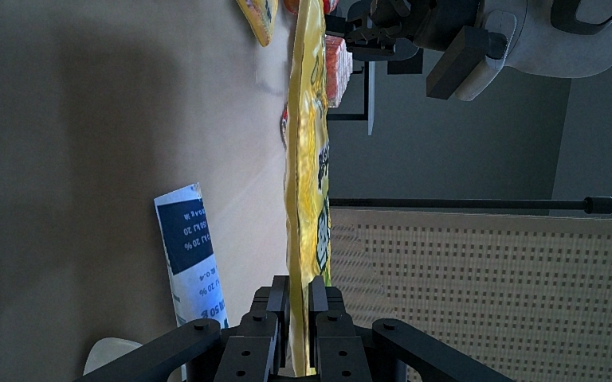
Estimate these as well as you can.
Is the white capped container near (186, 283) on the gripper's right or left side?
Left.
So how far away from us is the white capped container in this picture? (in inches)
12.0 inches.
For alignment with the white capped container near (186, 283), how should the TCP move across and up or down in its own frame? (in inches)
Left by 3.1 inches; down by 1.5 inches.
